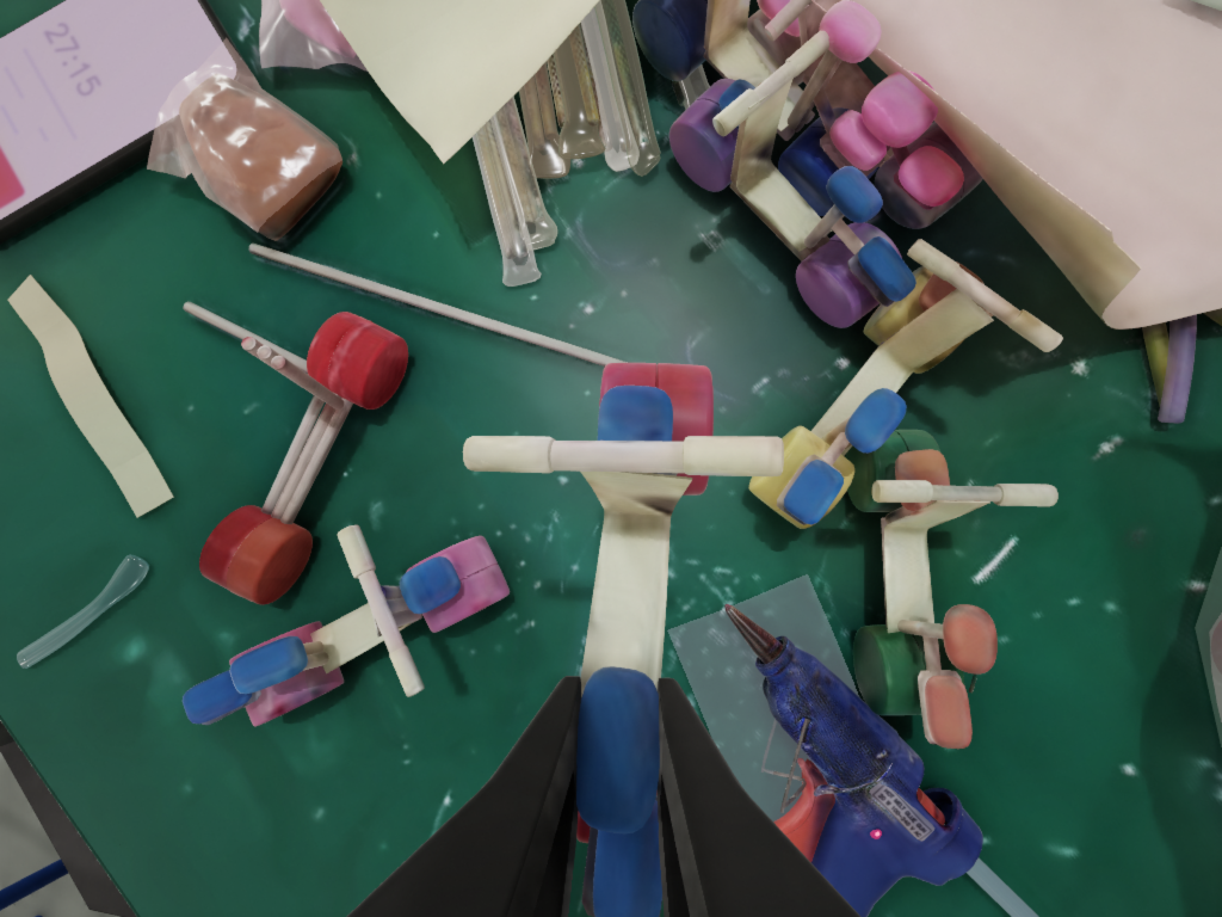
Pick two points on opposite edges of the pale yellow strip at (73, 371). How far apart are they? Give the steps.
Physical span ≈ 11.6 cm
Edges: (22, 283), (153, 508)
Span in the image = sqrt((153 - 22)^2 + (508 - 283)^2) = 260 px
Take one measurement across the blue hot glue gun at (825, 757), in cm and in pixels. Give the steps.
Physical span ≈ 4.6 cm
Edges: (782, 797), (874, 712)
Span in the image = sqrt((874 - 782)^2 + (797 - 712)^2) = 125 px
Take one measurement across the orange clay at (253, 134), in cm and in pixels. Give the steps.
Physical span ≈ 4.8 cm
Edges: (201, 189), (284, 104)
Span in the image = sqrt((284 - 201)^2 + (189 - 104)^2) = 119 px
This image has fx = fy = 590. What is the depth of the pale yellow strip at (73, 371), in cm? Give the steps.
Depth = focal length * physical span / span in the image = 590 * 11.6 / 260 = 26.3 cm
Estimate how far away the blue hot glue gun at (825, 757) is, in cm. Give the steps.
Depth = focal length * physical span / span in the image = 590 * 4.6 / 125 = 21.7 cm
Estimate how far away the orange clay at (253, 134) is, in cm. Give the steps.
Depth = focal length * physical span / span in the image = 590 * 4.8 / 119 = 23.8 cm
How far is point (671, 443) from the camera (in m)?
0.093
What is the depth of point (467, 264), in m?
0.256
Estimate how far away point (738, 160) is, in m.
0.217
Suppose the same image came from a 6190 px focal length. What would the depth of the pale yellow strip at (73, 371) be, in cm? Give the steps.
Depth = focal length * physical span / span in the image = 6190 * 11.6 / 260 = 276.2 cm
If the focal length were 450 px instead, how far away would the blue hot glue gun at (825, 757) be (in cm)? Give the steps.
Depth = focal length * physical span / span in the image = 450 * 4.6 / 125 = 16.6 cm
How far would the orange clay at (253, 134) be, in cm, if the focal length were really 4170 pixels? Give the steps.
Depth = focal length * physical span / span in the image = 4170 * 4.8 / 119 = 168.2 cm
